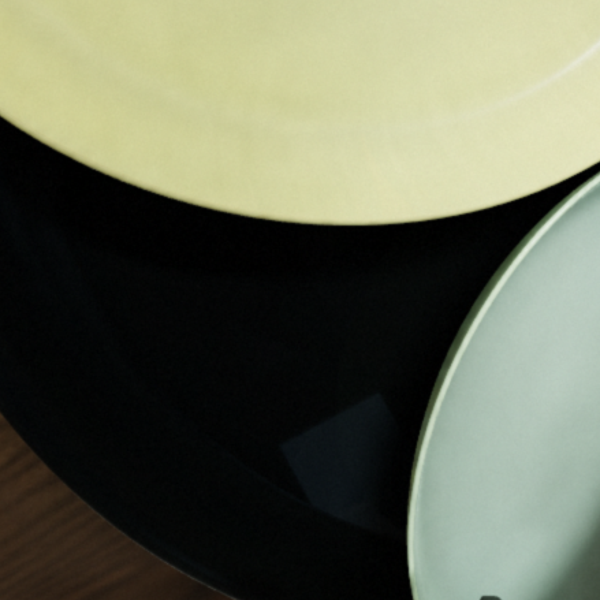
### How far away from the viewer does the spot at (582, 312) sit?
147 mm

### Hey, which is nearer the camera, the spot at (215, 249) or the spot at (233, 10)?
The spot at (233, 10)

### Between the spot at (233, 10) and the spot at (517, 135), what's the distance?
61 mm

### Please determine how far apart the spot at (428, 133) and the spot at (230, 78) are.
40 mm

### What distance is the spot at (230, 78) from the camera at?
111 mm

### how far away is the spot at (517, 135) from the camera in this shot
124 mm

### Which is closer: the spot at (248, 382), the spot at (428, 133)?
The spot at (428, 133)

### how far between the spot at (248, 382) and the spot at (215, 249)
32 mm

